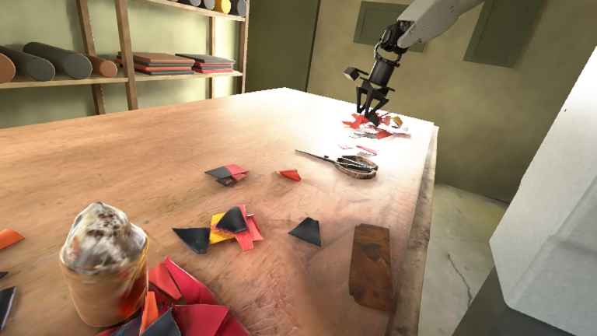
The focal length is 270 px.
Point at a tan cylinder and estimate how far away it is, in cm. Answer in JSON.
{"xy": [108, 249], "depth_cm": 23.3}
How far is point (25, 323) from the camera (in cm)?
26.3
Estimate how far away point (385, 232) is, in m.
0.463
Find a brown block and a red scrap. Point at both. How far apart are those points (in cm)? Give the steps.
Brown block: at (374, 276), depth ≈ 37.9 cm
Red scrap: at (165, 282), depth ≈ 32.4 cm
Difference in the image plane ≈ 26.7 cm
Depth difference = 37.9 - 32.4 = 5.5 cm
Distance = √(difference in the image plane² + depth difference²) = √(26.7² + 5.5²) = 27.3 cm
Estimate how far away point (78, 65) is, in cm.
145.7
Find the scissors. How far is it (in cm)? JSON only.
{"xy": [367, 176], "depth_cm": 66.2}
